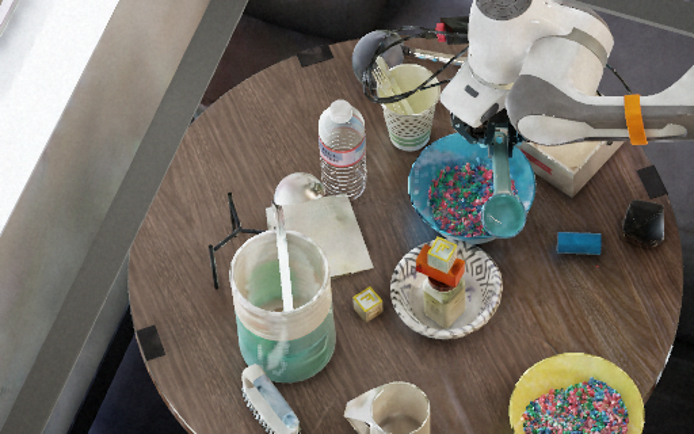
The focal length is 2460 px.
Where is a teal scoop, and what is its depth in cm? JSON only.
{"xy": [510, 219], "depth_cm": 333.4}
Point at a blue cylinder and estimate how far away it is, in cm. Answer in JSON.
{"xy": [593, 244], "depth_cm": 338.8}
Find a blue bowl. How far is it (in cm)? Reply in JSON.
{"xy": [416, 183], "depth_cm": 341.9}
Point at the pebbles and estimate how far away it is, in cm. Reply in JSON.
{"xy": [468, 219], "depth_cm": 343.5}
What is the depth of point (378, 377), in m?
3.320
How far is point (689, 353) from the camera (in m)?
4.477
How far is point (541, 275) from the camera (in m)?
3.396
